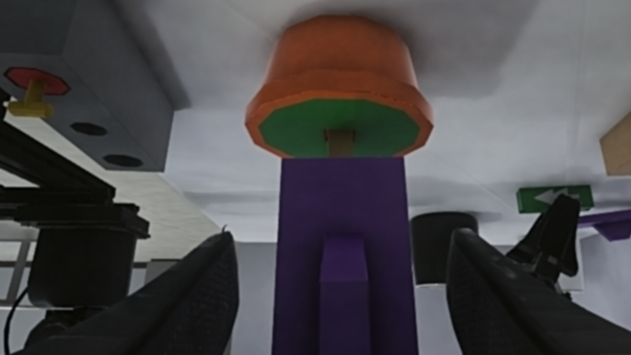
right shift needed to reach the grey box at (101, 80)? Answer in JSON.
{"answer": false}
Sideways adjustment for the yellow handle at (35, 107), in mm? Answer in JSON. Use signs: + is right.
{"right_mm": -118}
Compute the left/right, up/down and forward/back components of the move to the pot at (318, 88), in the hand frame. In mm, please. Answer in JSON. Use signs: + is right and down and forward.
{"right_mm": -10, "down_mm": -34, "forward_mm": 70}
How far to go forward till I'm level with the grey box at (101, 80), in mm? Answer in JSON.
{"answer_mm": 84}
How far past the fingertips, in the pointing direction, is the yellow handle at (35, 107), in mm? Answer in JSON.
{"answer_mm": 59}
